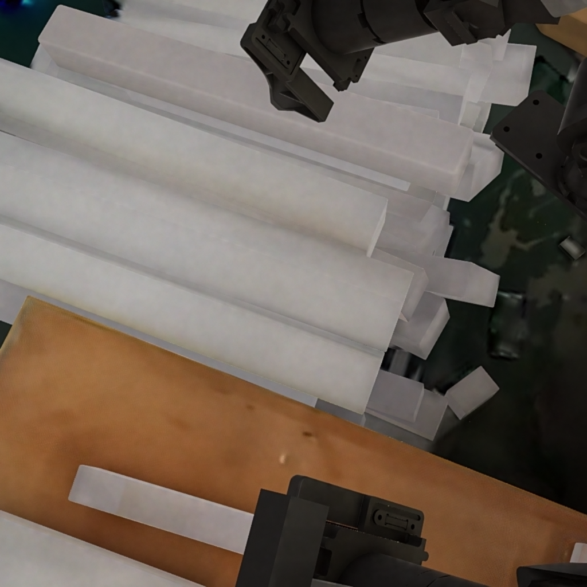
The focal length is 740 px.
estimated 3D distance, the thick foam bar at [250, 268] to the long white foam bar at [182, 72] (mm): 233
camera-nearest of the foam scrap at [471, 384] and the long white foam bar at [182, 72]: long white foam bar
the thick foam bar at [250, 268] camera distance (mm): 687
